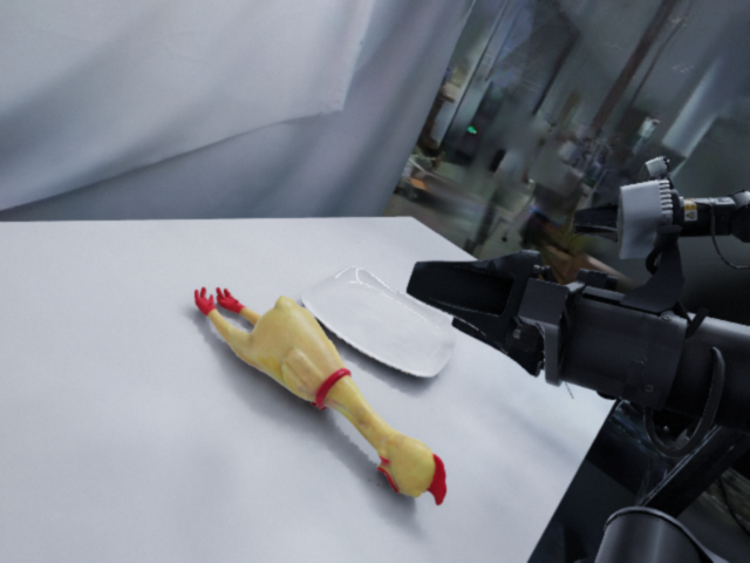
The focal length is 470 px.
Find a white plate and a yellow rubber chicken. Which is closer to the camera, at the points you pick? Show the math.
White plate: at (381, 337), depth ≈ 71.4 cm
Yellow rubber chicken: at (293, 327), depth ≈ 51.7 cm
Depths: 51.7 < 71.4
Closer: yellow rubber chicken
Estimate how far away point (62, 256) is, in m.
0.581
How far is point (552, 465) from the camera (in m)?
0.621
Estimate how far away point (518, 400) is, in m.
0.730
